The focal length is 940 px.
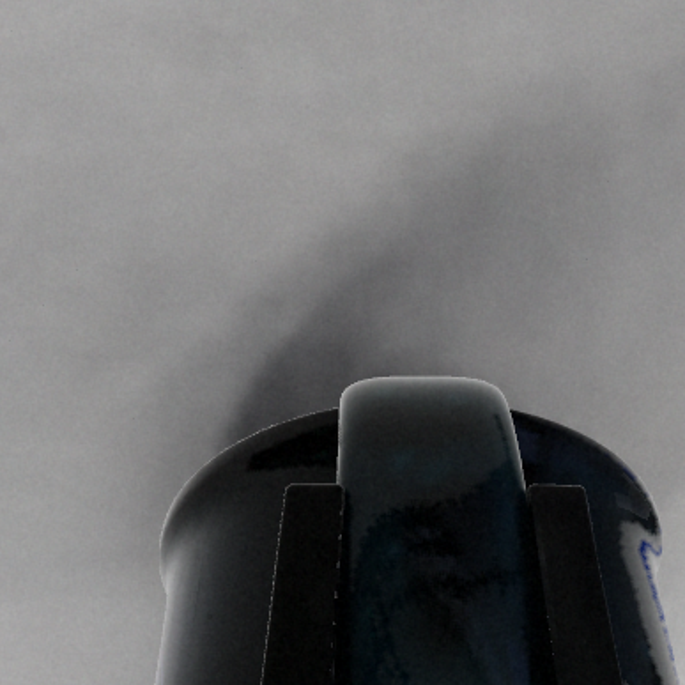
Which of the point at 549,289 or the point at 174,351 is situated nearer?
the point at 174,351

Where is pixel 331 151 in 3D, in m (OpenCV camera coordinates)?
(-0.002, -0.042, 0.207)

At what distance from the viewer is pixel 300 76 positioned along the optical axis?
7.81 inches

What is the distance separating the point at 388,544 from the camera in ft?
0.356

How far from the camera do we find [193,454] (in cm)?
22.1

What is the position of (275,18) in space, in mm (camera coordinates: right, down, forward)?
(-14, -66, 192)

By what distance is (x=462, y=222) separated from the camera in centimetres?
22.6

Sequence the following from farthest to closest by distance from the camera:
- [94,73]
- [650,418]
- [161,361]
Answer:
[650,418] > [161,361] > [94,73]

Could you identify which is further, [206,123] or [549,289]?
[549,289]

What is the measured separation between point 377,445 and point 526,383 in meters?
0.138

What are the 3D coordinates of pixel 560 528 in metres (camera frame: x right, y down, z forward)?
(0.025, 0.022, 0.109)

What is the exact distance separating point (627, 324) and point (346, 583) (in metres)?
0.173

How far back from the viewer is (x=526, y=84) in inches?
8.63

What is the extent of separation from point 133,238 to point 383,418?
0.305 ft

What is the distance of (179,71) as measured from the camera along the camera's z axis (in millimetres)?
189

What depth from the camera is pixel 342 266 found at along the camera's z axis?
218 mm

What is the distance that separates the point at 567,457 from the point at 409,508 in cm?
6.3

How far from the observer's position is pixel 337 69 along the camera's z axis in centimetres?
20.1

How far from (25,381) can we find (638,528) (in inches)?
4.98

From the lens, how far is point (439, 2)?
20.4cm

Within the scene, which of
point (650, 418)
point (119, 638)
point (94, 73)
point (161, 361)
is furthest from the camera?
point (650, 418)

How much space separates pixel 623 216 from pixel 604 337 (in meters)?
0.034

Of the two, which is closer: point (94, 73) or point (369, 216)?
point (94, 73)
